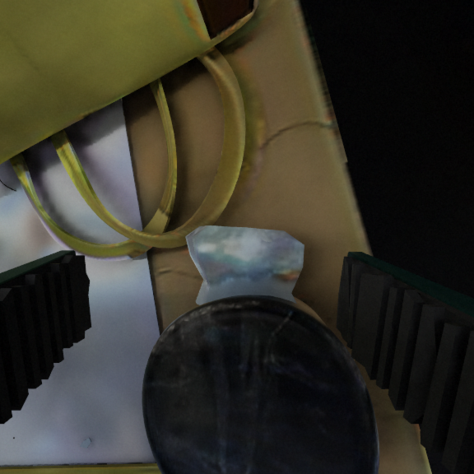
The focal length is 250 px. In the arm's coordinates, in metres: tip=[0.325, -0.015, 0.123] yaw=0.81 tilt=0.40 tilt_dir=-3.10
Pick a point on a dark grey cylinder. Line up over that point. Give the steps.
Dark grey cylinder: at (232, 352)
Spot straight below the gripper: (245, 276)
Error right in the image ≈ -0.003 m
Error up in the image ≈ -0.032 m
Image right, in the arm's axes = (cos(yaw), sin(yaw)) = (cos(0.81), sin(0.81)) = (0.689, 0.724)
Image up, in the arm's axes = (-sin(yaw), cos(yaw)) = (-0.724, 0.689)
Move = error right * image right + error up * image up = -0.003 * (0.689, 0.724) + (-0.032) * (-0.724, 0.689) = (0.021, -0.024) m
Target = tip + move = (0.325, -0.015) + (0.021, -0.024) = (0.346, -0.039) m
Length of the move = sqrt(0.021^2 + (-0.024)^2) = 0.032 m
Lined up before moving (within 0.02 m)? 0.032 >= 0.02, so no
